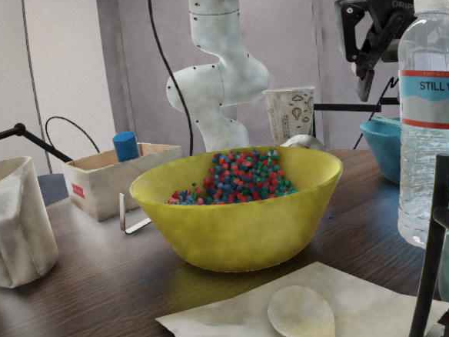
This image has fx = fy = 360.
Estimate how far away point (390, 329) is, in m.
0.162
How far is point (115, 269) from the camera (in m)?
0.300
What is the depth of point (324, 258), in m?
0.276
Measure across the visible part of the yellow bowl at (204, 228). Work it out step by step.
Actual span ≈ 12.8 cm
Edges: (151, 221), (330, 198)
Apparent span = √((330 - 151)² + (221 - 198)²) = 180 px
